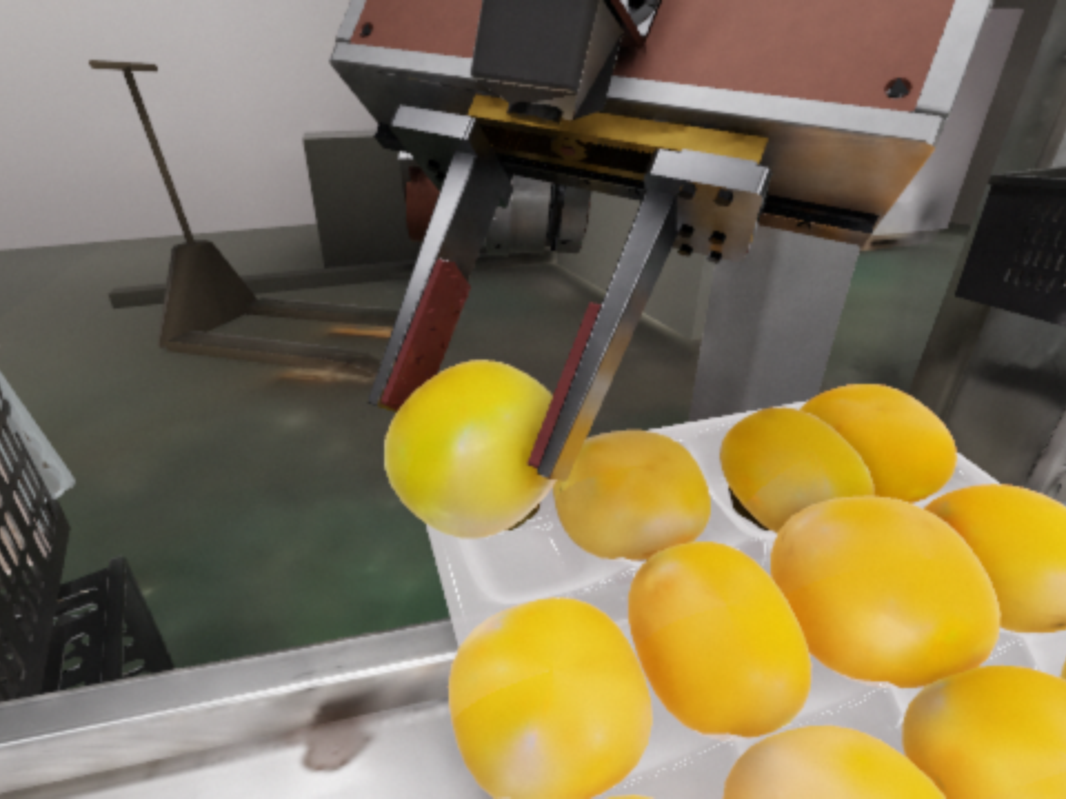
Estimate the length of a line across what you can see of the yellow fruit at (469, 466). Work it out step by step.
Real span ~ 4.8 cm
Opposite edges: (464, 361), (474, 539)
Apparent span = sqrt((474 - 464)**2 + (539 - 361)**2) = 178 px
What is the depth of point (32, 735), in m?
0.161
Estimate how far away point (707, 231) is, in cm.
14.2
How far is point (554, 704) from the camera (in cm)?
12.3
